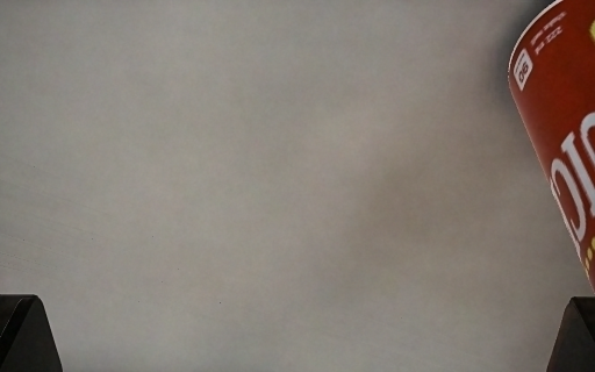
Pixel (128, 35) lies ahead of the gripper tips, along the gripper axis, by 115 mm.
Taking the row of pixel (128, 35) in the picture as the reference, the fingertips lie below it.
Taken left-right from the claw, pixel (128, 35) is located 57 mm left.
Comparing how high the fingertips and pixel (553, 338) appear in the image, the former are higher.
